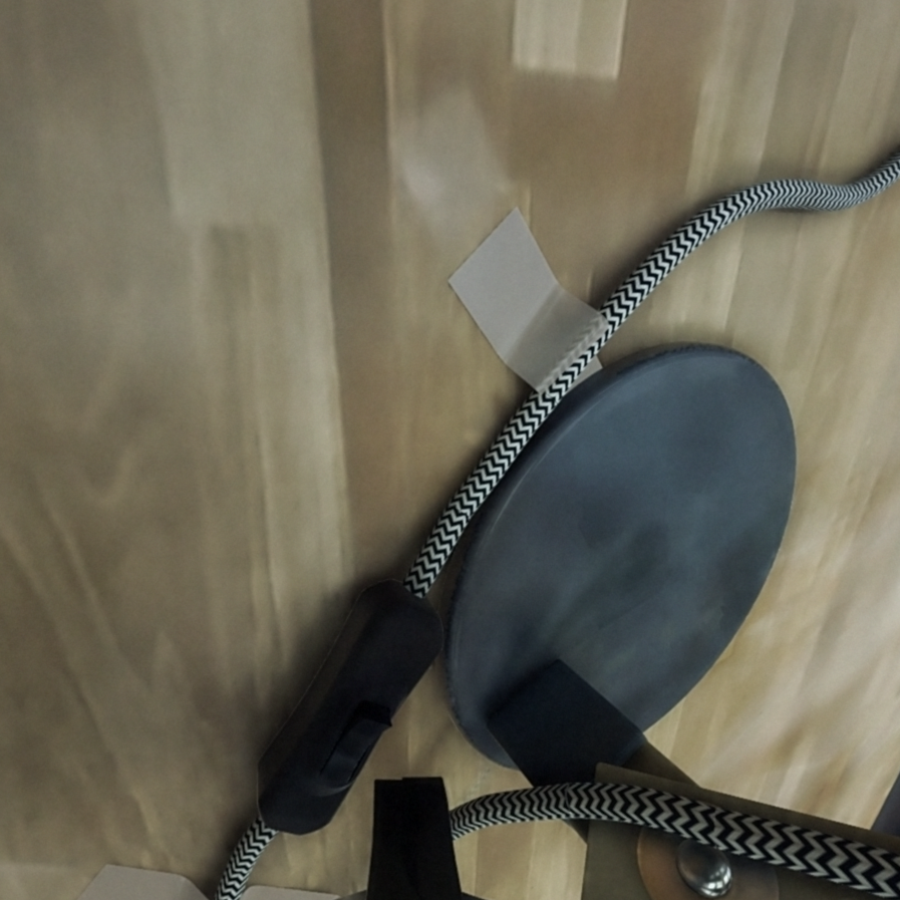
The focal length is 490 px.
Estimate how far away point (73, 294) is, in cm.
7.5
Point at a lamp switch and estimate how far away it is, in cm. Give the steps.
Pixel: (320, 766)
Endpoints: (273, 829), (416, 596)
Span in the image = sqrt((416 - 273)^2 + (829 - 596)^2) = 273 px
True span: about 6.2 cm
Depth = focal length * true span / span in the image = 490 * 6.2 / 273 = 11.1 cm
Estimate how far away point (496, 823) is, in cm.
12.0
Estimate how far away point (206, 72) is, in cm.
7.3
